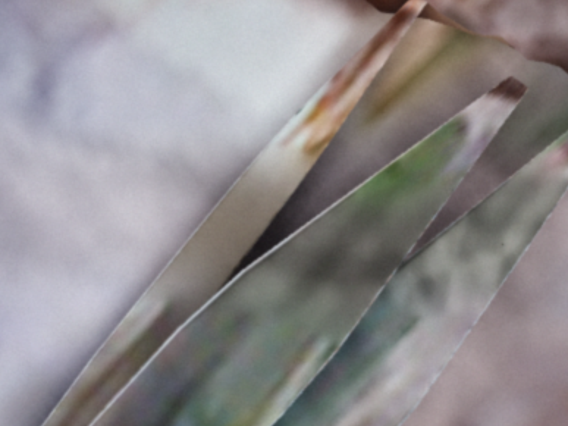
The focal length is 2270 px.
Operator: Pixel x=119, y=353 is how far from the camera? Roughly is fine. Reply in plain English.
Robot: 57 centimeters from the camera.
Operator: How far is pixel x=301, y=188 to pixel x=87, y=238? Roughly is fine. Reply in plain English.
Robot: The distance is about 6 centimeters.
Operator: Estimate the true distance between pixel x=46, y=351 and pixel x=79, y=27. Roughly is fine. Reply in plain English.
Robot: Roughly 9 centimeters in a straight line.
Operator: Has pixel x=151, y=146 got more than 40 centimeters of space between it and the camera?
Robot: yep
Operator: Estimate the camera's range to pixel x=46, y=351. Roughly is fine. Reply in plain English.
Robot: Roughly 58 centimeters.
